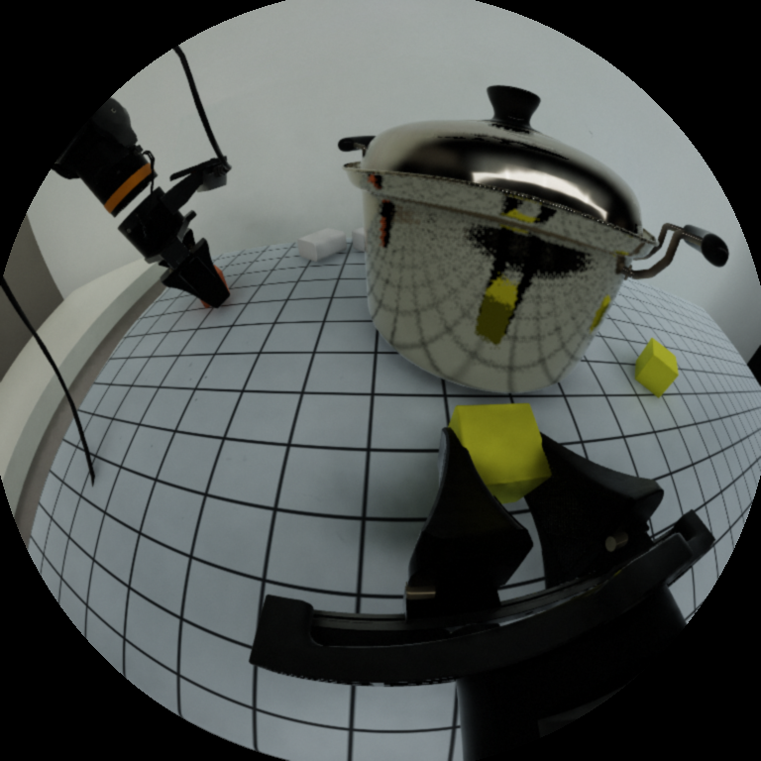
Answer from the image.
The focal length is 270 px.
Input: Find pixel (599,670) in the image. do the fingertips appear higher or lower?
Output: Higher.
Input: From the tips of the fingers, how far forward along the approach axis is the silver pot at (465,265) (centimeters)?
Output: 2.5 cm.
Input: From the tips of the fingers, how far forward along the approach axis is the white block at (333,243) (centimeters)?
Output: 25.3 cm.
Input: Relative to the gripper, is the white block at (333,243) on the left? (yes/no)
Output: Yes.
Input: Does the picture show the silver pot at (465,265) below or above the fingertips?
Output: Above.
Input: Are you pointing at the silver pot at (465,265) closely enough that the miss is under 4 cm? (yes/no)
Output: No.
